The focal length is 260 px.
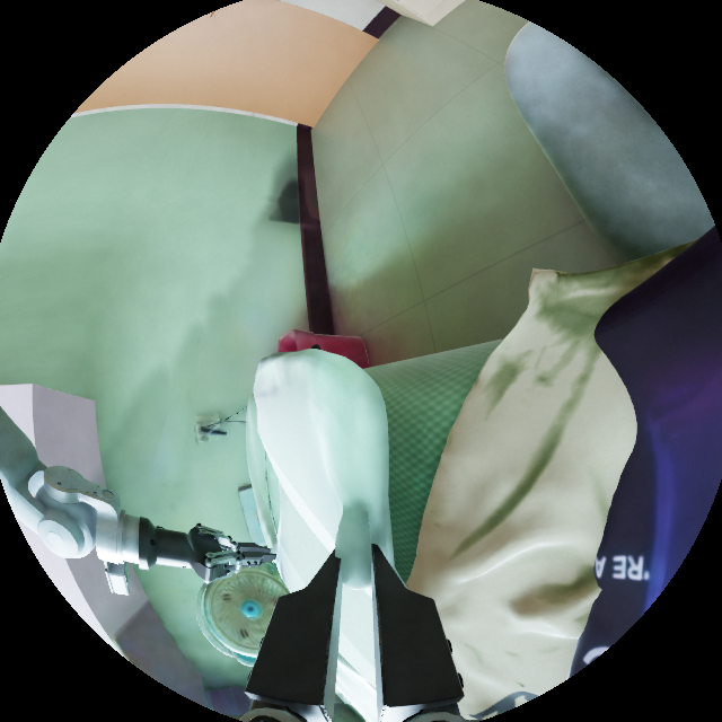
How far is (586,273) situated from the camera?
0.080 m

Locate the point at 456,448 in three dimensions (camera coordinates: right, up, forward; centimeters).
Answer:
(5.1, -4.7, 12.8)

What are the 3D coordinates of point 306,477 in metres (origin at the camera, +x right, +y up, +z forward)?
(-0.028, -0.059, 0.121)

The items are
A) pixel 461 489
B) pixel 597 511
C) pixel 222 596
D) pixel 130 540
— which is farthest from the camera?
pixel 222 596

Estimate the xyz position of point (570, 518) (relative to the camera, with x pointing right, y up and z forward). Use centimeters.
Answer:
(8.2, -6.2, 6.6)

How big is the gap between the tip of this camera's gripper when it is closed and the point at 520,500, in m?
0.068

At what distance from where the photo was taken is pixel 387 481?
7.0 cm

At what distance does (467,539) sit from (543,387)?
87 millimetres

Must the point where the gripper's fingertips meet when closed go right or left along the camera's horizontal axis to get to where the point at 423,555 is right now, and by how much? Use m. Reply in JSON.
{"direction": "right", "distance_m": 0.041}

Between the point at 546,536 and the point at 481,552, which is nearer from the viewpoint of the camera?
the point at 546,536

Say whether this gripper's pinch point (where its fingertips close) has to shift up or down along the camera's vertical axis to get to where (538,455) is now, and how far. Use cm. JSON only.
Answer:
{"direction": "up", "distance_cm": 2.3}

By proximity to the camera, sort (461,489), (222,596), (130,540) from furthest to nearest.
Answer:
(222,596) > (130,540) > (461,489)

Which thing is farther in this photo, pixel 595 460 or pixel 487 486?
pixel 487 486

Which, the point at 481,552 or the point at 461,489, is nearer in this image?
the point at 481,552

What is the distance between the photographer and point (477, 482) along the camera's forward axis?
0.115 meters

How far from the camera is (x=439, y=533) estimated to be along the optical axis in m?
0.128

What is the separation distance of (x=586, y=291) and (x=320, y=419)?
0.398 feet

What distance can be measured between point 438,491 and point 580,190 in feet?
1.167

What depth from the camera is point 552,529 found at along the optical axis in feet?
0.225

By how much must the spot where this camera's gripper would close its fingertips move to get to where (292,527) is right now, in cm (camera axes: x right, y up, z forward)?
(-7.9, -13.3, 18.3)

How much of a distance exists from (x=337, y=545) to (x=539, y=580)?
0.369 ft

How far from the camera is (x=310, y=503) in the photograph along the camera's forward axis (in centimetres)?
12.1

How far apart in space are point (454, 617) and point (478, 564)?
3.24 inches

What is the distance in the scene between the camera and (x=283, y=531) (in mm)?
286

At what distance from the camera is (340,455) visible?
75 millimetres

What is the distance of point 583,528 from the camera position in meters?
0.062

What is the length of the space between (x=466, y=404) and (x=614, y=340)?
8.2cm
